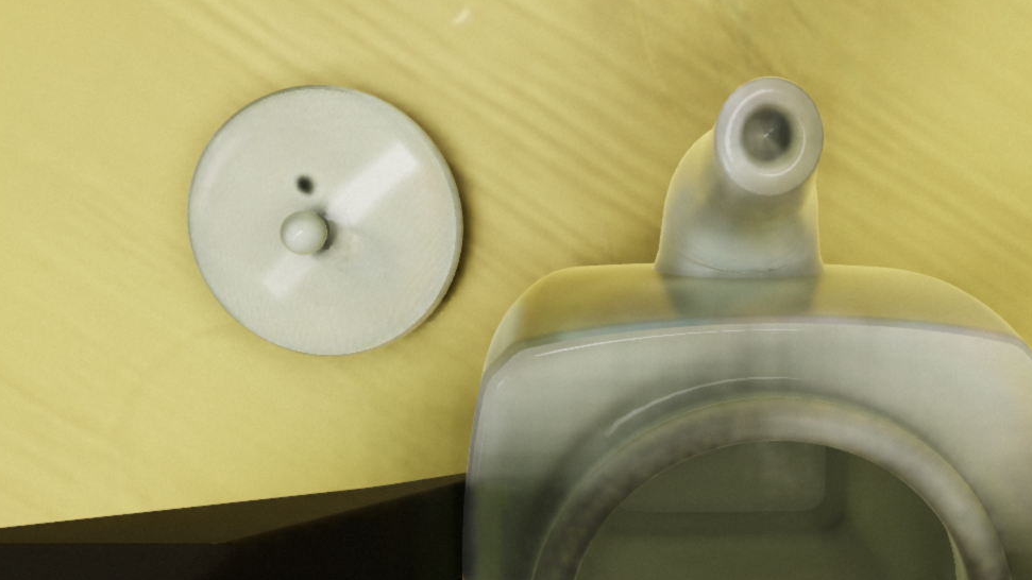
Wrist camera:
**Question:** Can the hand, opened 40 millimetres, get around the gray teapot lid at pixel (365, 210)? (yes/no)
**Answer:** No

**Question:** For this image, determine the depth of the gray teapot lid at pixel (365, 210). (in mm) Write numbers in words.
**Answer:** One hundred seventy-eight millimetres

